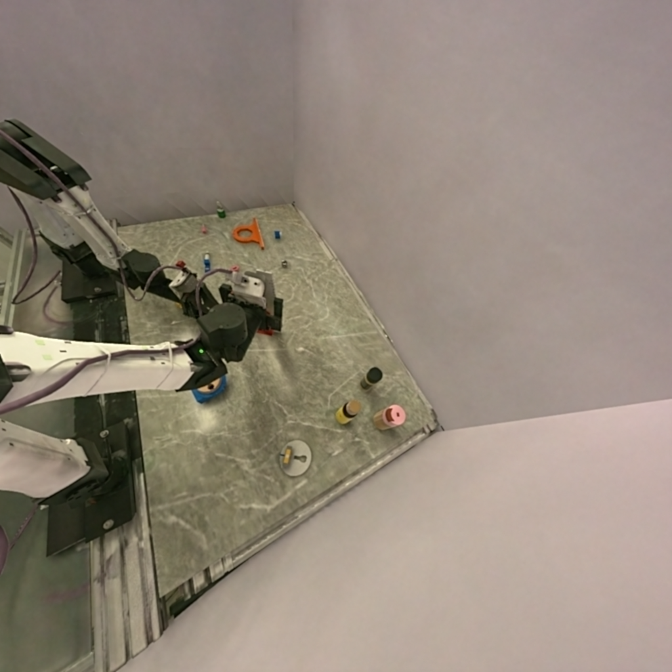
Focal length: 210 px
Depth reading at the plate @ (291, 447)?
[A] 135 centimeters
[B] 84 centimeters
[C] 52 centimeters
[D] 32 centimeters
C
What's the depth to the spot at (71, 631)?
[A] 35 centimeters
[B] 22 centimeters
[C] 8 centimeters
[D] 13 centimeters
A
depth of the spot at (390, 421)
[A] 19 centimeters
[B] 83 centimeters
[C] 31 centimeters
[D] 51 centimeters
D
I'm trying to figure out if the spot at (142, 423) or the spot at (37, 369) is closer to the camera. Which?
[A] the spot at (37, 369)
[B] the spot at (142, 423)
A
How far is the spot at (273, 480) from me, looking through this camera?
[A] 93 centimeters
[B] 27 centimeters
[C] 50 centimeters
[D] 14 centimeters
C
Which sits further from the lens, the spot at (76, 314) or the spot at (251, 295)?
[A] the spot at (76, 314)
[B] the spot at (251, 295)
A
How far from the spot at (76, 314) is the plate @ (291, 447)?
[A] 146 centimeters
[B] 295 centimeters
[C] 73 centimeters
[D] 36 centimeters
C
